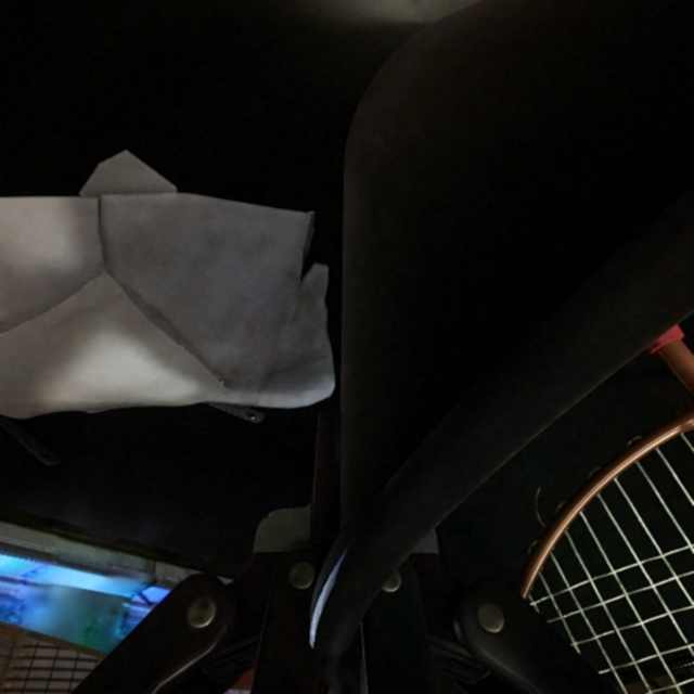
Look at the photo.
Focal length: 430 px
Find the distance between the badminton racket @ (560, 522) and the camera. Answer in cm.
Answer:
15.7 centimetres
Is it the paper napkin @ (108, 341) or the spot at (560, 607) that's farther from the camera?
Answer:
the paper napkin @ (108, 341)
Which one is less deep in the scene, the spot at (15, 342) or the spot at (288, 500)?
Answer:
the spot at (15, 342)
